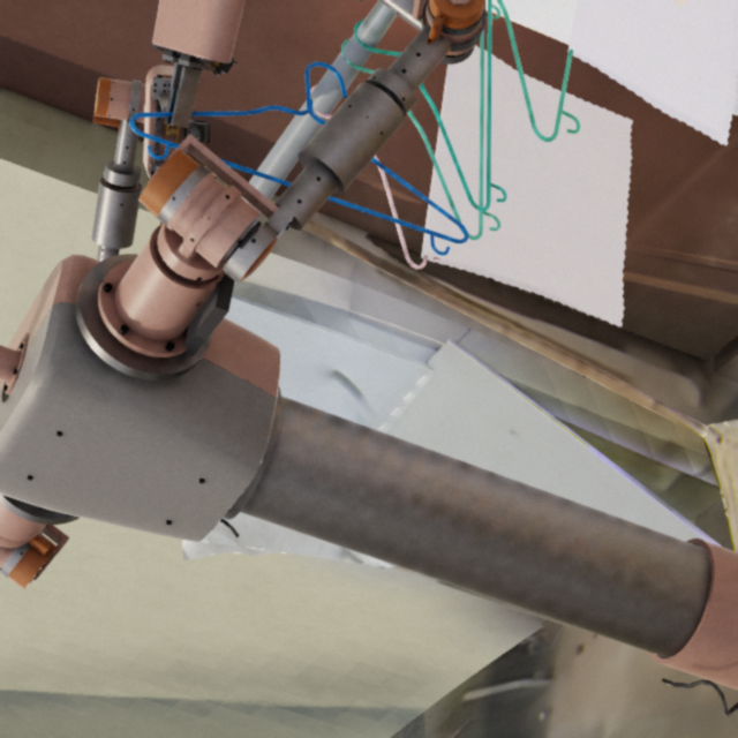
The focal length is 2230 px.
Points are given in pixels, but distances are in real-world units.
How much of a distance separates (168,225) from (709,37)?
2.699 ft

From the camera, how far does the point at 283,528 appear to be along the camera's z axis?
143.53 inches

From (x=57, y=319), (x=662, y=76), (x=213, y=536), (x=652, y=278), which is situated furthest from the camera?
(x=652, y=278)

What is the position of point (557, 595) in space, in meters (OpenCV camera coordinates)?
(0.245, 0.294, 2.890)

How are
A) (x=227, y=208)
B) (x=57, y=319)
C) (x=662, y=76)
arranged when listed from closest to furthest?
(x=227, y=208) → (x=57, y=319) → (x=662, y=76)

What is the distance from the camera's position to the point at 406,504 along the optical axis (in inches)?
110.53

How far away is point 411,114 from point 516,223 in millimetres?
243

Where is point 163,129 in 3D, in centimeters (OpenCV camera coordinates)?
(-26.8, -31.1, 289.5)

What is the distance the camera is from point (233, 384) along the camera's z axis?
8.829 ft

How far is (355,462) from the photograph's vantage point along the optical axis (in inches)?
109.88

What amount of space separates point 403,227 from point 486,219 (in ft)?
4.53

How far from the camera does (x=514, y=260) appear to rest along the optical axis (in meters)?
3.04

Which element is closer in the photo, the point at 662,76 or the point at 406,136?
the point at 662,76

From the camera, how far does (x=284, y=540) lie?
364.7cm

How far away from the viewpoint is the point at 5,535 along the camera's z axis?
2.96 meters

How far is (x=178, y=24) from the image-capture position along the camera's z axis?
8.671ft

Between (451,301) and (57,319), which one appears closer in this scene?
(57,319)

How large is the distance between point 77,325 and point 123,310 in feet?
0.24

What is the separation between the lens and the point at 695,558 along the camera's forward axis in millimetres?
2959

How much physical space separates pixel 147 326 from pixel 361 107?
35.4cm

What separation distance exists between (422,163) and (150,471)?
1.68 meters

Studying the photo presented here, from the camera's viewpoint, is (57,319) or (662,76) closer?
(57,319)

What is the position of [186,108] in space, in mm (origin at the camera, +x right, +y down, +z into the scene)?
(-219, -311, 2661)
